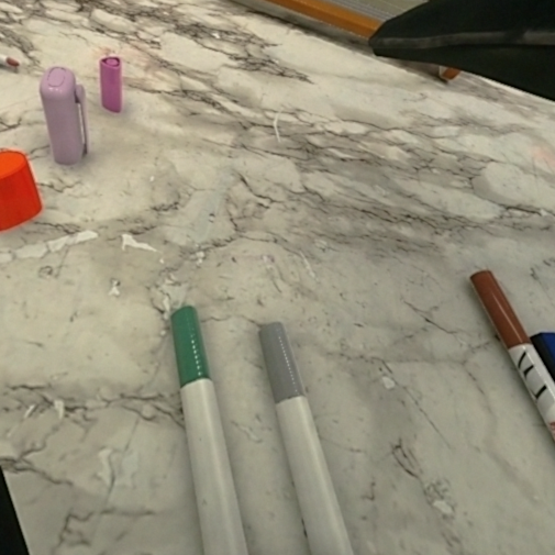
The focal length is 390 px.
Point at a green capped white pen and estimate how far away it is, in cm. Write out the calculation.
Location: (208, 479)
Edge pixels: (201, 524), (240, 516)
Span in the image = √((240 - 201)² + (524 - 516)²) = 40 px
Physical span ≈ 1.3 cm
Distance = focal length · physical span / span in the image = 390 · 1.3 / 40 = 12.7 cm
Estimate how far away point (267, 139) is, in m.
0.255
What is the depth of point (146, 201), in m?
0.203
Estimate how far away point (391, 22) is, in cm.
14.9
